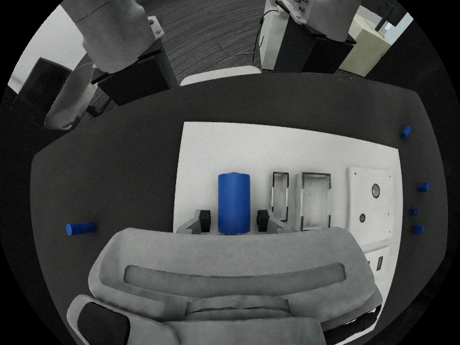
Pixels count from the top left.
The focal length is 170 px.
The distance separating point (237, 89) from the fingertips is 173 millimeters.
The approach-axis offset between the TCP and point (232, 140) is 55 millimeters.
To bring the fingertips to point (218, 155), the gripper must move 18 millimeters left, 51 millimeters up and 45 millimeters forward.
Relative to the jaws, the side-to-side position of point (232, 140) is 1 millimeter left.
